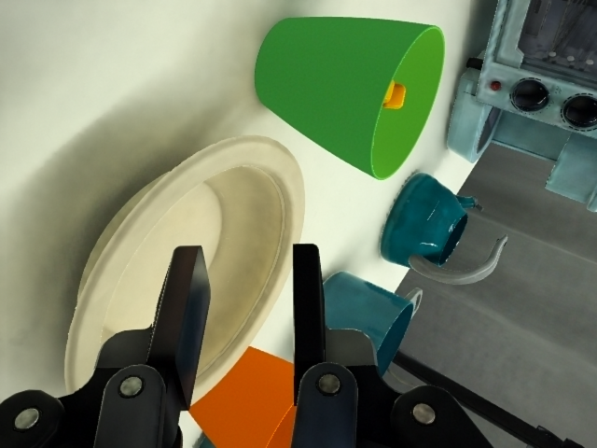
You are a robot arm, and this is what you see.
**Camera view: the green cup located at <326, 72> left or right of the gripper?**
right

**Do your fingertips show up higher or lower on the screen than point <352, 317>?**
higher

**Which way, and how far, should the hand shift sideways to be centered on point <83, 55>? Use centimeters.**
6.3 left

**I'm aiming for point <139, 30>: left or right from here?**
left

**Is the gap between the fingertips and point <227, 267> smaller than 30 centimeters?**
yes

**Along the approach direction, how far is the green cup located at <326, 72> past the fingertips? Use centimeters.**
11.9

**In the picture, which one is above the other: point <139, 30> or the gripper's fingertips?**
point <139, 30>

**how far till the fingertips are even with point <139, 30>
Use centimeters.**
9.5

